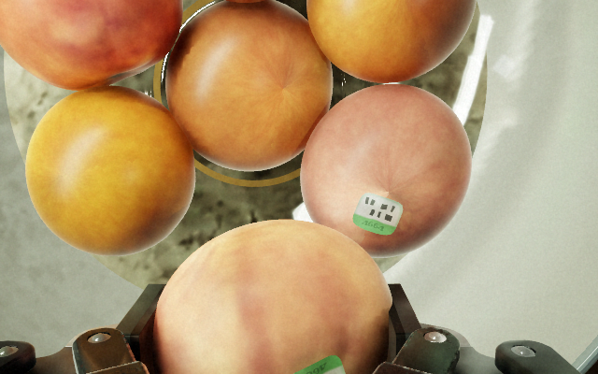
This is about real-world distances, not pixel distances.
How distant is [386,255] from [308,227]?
0.06 metres

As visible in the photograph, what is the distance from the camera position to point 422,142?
17.7 cm

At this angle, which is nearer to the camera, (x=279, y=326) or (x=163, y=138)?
(x=279, y=326)

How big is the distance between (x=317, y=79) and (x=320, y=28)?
0.02 meters

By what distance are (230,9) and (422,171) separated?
90mm

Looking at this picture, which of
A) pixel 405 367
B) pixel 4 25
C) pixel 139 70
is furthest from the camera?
pixel 139 70

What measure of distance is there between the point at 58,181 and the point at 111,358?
0.09m

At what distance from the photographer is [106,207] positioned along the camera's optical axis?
17.9 cm

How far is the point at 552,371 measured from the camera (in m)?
0.11

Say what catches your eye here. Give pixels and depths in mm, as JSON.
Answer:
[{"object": "orange round fruit", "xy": [219, 76], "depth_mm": 183}, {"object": "round pinkish fruit", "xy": [412, 189], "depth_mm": 177}]

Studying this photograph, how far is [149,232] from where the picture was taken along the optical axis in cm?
19.1

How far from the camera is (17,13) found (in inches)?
6.39

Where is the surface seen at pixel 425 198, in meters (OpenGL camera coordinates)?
(0.043, -0.004, -0.179)

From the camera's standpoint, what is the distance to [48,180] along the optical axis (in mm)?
180

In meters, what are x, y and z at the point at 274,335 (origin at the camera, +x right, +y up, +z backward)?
(-0.006, -0.036, -0.127)

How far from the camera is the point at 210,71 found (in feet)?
0.60

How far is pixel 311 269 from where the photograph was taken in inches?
5.28

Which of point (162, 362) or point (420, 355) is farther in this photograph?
point (162, 362)
